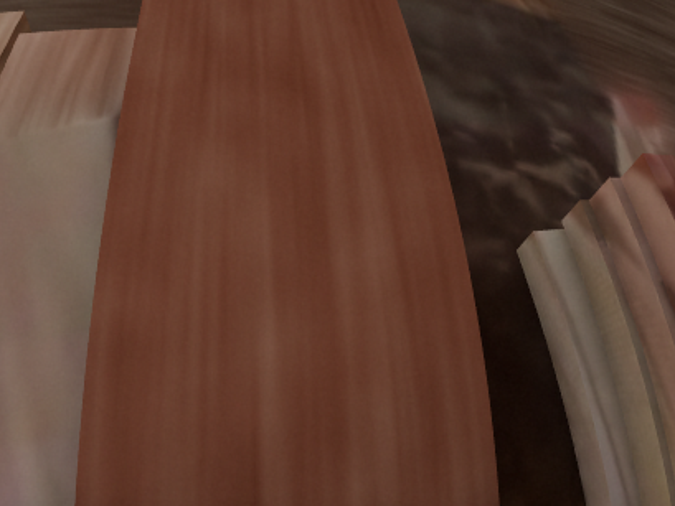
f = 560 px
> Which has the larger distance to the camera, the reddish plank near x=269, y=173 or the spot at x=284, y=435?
the reddish plank near x=269, y=173
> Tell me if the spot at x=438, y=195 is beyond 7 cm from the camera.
yes
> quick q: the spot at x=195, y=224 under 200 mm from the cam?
yes
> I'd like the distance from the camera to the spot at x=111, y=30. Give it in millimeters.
~176 mm
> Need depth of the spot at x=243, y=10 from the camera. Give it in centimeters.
~14.0 cm
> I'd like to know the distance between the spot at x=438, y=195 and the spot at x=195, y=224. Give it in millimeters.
~51 mm
